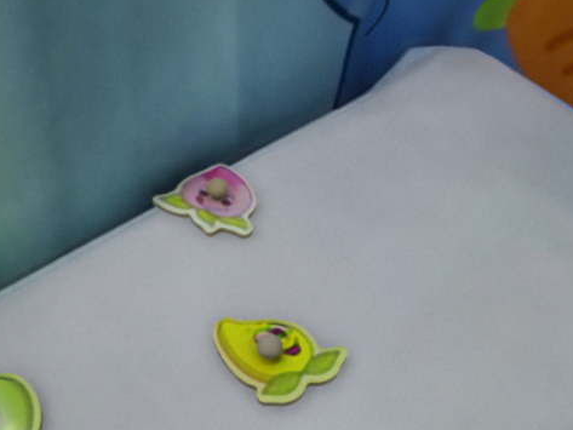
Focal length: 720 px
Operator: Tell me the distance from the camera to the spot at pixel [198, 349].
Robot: 36 cm
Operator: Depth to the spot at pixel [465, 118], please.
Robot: 49 cm
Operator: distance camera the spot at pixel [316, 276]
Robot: 39 cm
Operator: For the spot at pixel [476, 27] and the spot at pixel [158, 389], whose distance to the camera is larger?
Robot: the spot at pixel [476, 27]
